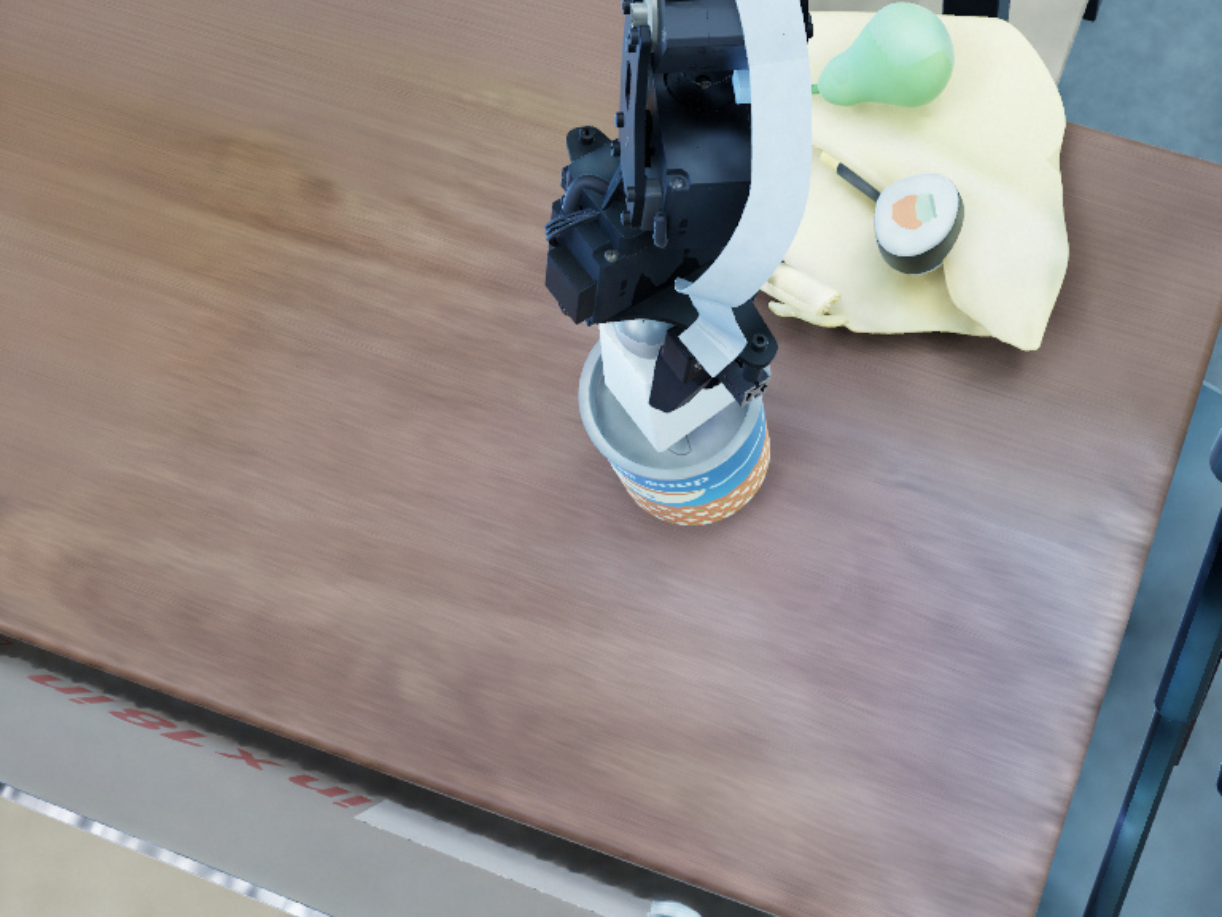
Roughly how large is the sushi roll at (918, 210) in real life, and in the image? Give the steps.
Physical span ≈ 4.0 cm
Endpoints: (918, 173), (918, 275)
Span in the image = 275 - 173 = 102 px
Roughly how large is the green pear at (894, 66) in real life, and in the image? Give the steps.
Physical span ≈ 4.6 cm
Endpoints: (858, 104), (940, 20)
Span in the image = sqrt((940 - 858)^2 + (104 - 20)^2) = 117 px
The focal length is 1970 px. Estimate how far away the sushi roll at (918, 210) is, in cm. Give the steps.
Distance = focal length * physical span / span in the image = 1970 * 4.0 / 102 = 77.3 cm
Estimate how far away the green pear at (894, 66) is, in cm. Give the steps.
Distance = focal length * physical span / span in the image = 1970 * 4.6 / 117 = 77.5 cm
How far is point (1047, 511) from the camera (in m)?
0.755
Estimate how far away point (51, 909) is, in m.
0.763
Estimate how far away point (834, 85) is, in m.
0.781
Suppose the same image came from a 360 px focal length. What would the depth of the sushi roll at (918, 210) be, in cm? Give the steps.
Distance = focal length * physical span / span in the image = 360 * 4.0 / 102 = 14.1 cm
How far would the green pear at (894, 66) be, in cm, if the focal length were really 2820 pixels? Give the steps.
Distance = focal length * physical span / span in the image = 2820 * 4.6 / 117 = 110.9 cm
